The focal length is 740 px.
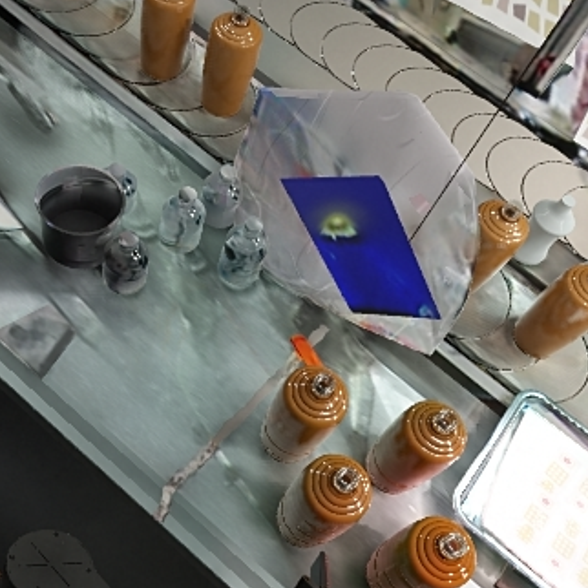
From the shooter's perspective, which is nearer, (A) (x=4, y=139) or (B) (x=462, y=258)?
(B) (x=462, y=258)

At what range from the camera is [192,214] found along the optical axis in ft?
3.595

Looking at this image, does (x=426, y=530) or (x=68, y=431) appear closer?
(x=426, y=530)

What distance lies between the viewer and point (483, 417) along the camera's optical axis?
44.95 inches

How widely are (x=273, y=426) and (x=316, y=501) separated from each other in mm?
141

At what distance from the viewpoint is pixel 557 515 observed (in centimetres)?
102.9

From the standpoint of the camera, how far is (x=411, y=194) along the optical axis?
1.015m

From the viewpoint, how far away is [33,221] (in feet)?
3.660

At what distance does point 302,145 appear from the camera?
110.7 centimetres

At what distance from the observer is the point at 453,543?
833mm

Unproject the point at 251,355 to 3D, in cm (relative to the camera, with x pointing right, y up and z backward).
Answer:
(-6.5, -9.1, -109.3)

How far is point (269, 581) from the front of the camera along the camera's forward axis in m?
0.927

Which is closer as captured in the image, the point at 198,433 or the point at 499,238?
the point at 198,433

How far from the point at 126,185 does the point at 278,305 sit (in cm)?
29.7

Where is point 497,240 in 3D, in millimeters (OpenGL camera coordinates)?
(287, 75, -1095)

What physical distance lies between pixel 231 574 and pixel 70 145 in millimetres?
733

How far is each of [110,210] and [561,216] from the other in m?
0.703
